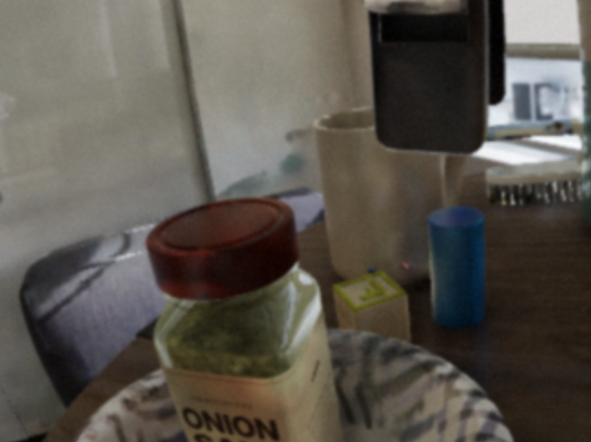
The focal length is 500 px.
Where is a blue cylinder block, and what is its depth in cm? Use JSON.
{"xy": [463, 261], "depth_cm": 24.3}
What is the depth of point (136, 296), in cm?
120.4
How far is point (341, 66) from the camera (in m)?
1.764
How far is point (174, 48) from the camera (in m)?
1.482
